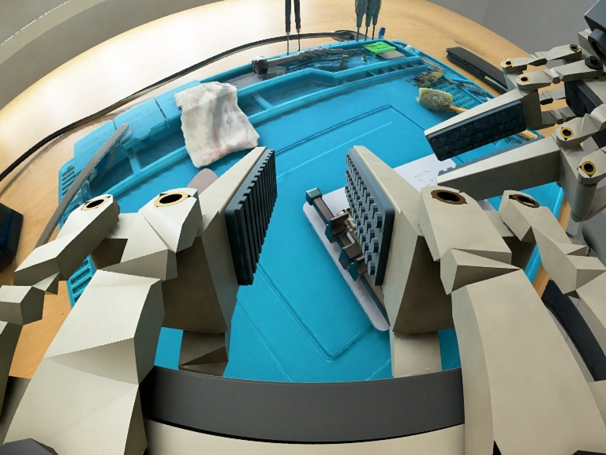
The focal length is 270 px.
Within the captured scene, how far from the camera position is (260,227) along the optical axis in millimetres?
71

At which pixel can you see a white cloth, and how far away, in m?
(232, 132), 0.175 m

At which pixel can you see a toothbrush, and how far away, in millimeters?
(428, 95), 207 millimeters

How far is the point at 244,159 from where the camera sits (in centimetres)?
8.0

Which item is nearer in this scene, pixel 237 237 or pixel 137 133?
pixel 237 237

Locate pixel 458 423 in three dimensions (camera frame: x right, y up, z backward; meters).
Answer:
(0.012, -0.014, -0.014)

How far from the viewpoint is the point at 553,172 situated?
7.6cm

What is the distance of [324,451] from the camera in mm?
13

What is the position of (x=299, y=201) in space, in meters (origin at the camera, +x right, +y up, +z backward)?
(-0.002, 0.015, -0.154)

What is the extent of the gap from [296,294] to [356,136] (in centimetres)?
12.6

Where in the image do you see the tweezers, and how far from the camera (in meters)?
(52, 226), 0.126 meters

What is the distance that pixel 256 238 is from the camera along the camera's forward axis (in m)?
0.065

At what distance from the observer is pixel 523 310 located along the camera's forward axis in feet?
0.055

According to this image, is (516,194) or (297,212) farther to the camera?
(297,212)

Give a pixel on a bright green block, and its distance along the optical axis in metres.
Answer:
(377,47), 0.272 metres

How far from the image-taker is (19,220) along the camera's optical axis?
0.134 meters

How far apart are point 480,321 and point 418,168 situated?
0.558ft

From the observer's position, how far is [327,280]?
0.130 m

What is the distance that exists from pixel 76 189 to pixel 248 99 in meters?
0.156

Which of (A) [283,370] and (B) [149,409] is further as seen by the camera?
(A) [283,370]

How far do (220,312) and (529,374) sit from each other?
0.153ft

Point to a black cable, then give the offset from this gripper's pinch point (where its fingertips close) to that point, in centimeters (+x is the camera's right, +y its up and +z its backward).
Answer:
[57,132], offset (-27.0, 8.3, -9.1)
